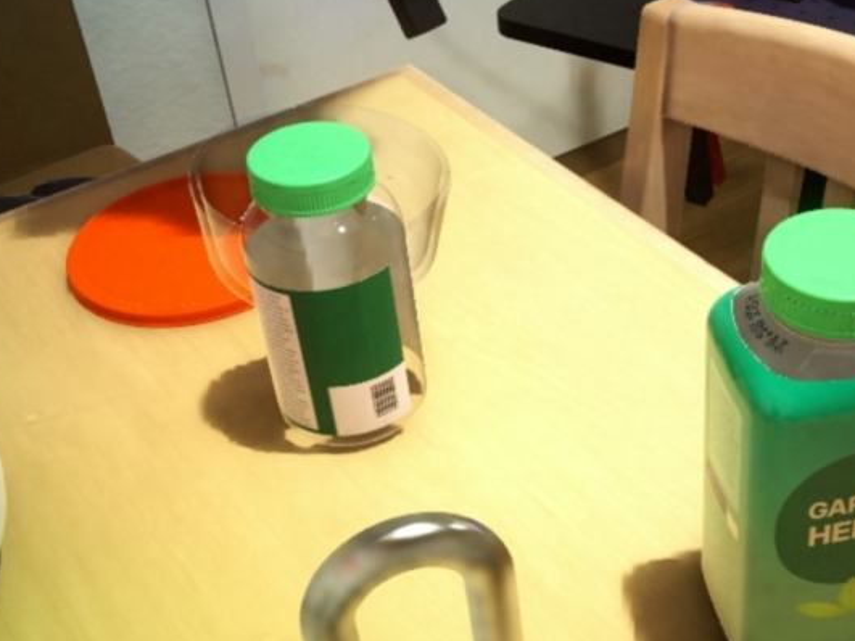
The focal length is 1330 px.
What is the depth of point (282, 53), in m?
1.97
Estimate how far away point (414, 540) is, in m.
0.22
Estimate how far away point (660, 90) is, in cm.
89.0
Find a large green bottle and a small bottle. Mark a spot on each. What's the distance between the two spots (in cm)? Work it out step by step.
Large green bottle: pixel (780, 408), depth ≈ 47.2 cm
Small bottle: pixel (358, 327), depth ≈ 64.4 cm
Offset in the image plane ≈ 17.9 cm
Depth offset = 64.4 - 47.2 = 17.2 cm
Distance = √(offset in the image plane² + depth offset²) = √(17.9² + 17.2²) = 24.8 cm
